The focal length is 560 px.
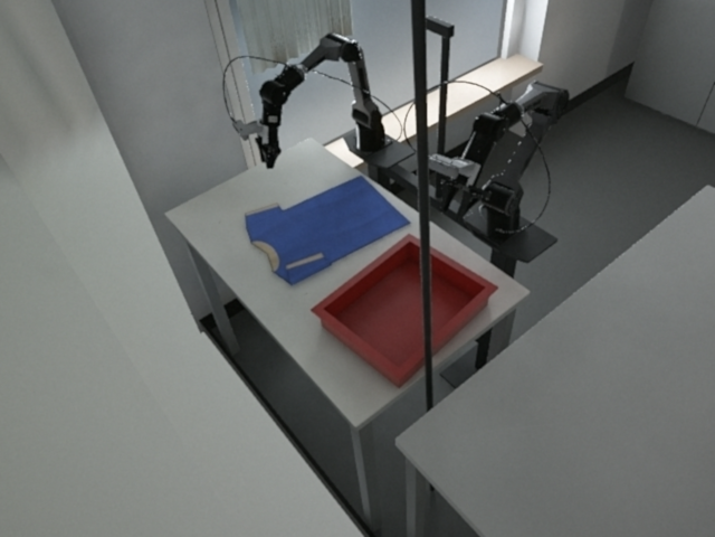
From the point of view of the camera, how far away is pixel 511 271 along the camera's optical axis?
1.756 m

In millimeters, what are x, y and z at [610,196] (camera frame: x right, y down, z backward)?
(1271, -362, -2830)

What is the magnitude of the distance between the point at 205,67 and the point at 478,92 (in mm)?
1453

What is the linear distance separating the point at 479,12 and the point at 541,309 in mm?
1451

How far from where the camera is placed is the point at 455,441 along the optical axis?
118.9 centimetres

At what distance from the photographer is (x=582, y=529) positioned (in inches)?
41.43

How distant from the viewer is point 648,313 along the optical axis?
1382mm

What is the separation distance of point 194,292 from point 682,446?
1738 millimetres

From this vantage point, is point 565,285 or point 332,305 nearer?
point 332,305

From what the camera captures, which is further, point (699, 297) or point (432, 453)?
point (699, 297)

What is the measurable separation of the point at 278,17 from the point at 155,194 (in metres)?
0.736

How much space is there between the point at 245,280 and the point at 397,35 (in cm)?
145.4

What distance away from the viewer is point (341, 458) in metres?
1.981

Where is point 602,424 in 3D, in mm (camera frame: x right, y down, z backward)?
(519, 330, -1192)

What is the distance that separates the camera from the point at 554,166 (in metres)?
3.028

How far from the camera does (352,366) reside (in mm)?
1348

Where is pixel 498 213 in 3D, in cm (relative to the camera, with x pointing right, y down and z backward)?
(38.5, -15.1, -153.5)

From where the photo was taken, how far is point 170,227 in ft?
6.595

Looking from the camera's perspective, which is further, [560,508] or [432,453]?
[432,453]

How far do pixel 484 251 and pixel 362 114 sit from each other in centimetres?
105.4

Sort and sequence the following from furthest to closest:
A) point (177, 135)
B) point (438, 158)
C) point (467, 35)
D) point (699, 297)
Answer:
1. point (467, 35)
2. point (177, 135)
3. point (699, 297)
4. point (438, 158)

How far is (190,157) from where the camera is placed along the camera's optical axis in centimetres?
190.6

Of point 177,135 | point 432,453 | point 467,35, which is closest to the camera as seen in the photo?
point 432,453
